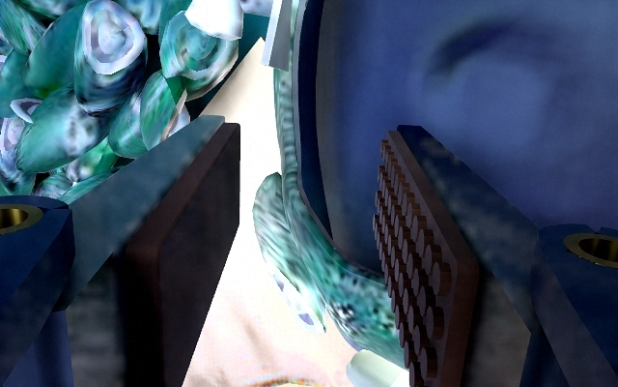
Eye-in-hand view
Q: Depth reading at the spot at (x=547, y=199)? Roughly is fine.
A: Roughly 11cm
Q: Find the distance between the spot at (x=485, y=54) and the camera. Roughly is fine.
A: Roughly 11cm
Q: Identify the one closer to the camera: the spot at (x=210, y=44) or the spot at (x=216, y=260).
A: The spot at (x=216, y=260)
Q: From where the camera is, is the spot at (x=112, y=21) the more distant one compared to the spot at (x=426, y=186)?
A: Yes
Q: So how far away from us is the spot at (x=245, y=91) in this picture? Roughly is fine.
A: Roughly 17cm
Q: Quick check: how far is the spot at (x=245, y=91) from the spot at (x=216, y=260)? Roughly is fine.
A: Roughly 10cm
Q: Report the point-to-point distance between the spot at (x=112, y=21) and the spot at (x=210, y=44). Roughly is fine.
A: Roughly 5cm
